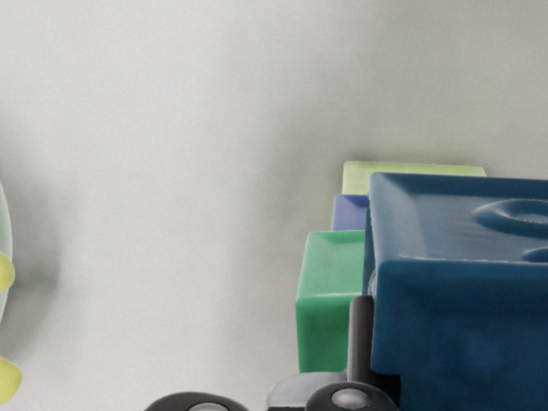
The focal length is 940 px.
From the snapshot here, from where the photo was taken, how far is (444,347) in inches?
5.28

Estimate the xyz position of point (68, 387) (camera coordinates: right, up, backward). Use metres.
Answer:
(-0.087, -0.078, -0.404)

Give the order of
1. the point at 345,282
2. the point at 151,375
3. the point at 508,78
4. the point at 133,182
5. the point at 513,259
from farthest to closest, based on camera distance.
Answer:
1. the point at 151,375
2. the point at 133,182
3. the point at 508,78
4. the point at 345,282
5. the point at 513,259

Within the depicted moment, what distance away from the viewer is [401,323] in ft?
0.431

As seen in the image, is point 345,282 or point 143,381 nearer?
point 345,282

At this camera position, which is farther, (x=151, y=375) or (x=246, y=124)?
(x=151, y=375)

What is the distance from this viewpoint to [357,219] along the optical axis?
0.291 metres

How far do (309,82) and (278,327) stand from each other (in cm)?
10.2

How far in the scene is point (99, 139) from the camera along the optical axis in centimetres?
37.1

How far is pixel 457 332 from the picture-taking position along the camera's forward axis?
5.24 inches

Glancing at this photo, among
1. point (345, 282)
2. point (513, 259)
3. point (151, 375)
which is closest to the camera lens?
point (513, 259)

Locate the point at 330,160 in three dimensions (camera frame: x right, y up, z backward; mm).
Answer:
(22, 17, -365)

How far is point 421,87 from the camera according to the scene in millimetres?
354

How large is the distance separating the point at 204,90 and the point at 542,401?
24.7cm

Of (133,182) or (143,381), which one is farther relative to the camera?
(143,381)

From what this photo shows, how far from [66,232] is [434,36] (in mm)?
165

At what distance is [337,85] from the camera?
357 millimetres

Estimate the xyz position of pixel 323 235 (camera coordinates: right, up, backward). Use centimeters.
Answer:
(1.3, -0.8, -25.6)

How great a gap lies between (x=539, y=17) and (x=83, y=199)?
0.189 metres

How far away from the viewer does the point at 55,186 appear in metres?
0.378

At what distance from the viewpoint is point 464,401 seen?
0.136m
